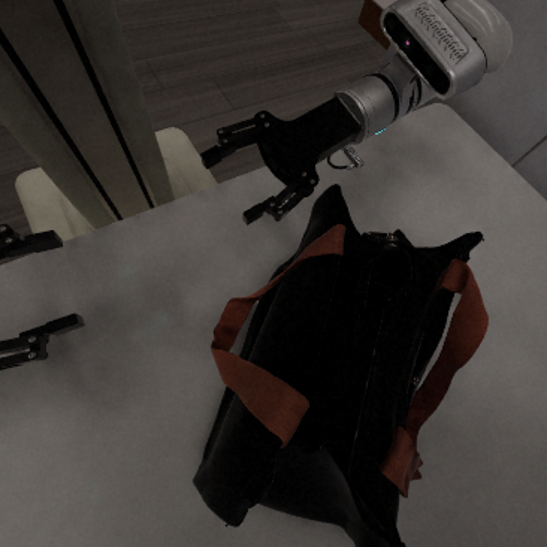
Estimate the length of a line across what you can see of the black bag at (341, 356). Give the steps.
Physical span ≈ 24.6 cm
Opposite edges: (291, 515), (381, 233)
Apparent span = √((381 − 291)² + (515 − 233)²) = 296 px
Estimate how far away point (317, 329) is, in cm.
20.9
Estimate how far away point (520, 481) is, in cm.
34.7
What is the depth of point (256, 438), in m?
0.18
